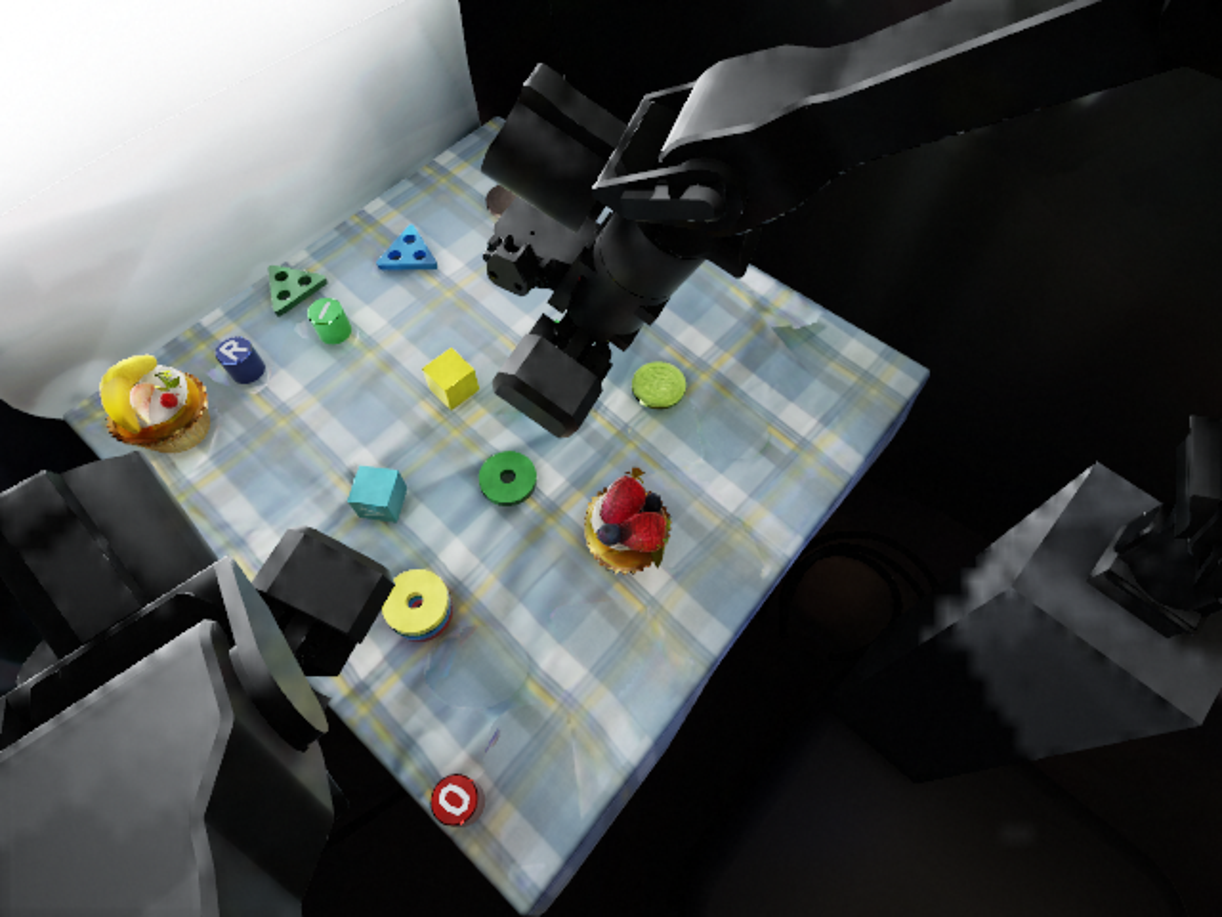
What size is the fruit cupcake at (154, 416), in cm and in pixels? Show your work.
Real span ≈ 6.9 cm
Edge pixels: (154, 357), (154, 450)
Span in pixels = 450 - 357 = 93 px
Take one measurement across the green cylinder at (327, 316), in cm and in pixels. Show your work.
Real span ≈ 3.9 cm
Edge pixels: (319, 300), (341, 343)
Span in pixels = √((341 - 319)² + (343 - 300)²) = 48 px
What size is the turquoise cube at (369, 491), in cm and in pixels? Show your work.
Real span ≈ 3.9 cm
Edge pixels: (351, 488), (404, 499)
Span in pixels = √((404 - 351)² + (499 - 488)²) = 54 px
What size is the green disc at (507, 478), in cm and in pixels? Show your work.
Real span ≈ 4.3 cm
Edge pixels: (479, 478), (536, 478)
Span in pixels = 536 - 479 = 57 px
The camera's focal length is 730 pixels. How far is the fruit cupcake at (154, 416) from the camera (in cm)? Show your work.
Depth = focal length × real span / span in pixels = 730 × 6.9 / 93 = 54.2 cm
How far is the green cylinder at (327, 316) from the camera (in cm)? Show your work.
Depth = focal length × real span / span in pixels = 730 × 3.9 / 48 = 59.3 cm
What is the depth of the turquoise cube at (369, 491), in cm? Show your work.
Depth = focal length × real span / span in pixels = 730 × 3.9 / 54 = 52.7 cm
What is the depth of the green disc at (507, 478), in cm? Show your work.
Depth = focal length × real span / span in pixels = 730 × 4.3 / 57 = 55.1 cm
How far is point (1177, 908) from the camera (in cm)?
87.4
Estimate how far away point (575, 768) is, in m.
0.468
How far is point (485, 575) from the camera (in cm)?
52.8
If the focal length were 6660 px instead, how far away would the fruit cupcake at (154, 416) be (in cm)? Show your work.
Depth = focal length × real span / span in pixels = 6660 × 6.9 / 93 = 494.1 cm
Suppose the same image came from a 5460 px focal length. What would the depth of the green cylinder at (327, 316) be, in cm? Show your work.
Depth = focal length × real span / span in pixels = 5460 × 3.9 / 48 = 443.6 cm
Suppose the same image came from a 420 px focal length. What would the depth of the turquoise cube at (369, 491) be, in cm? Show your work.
Depth = focal length × real span / span in pixels = 420 × 3.9 / 54 = 30.3 cm
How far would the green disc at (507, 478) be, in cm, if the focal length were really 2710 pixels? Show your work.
Depth = focal length × real span / span in pixels = 2710 × 4.3 / 57 = 204.4 cm
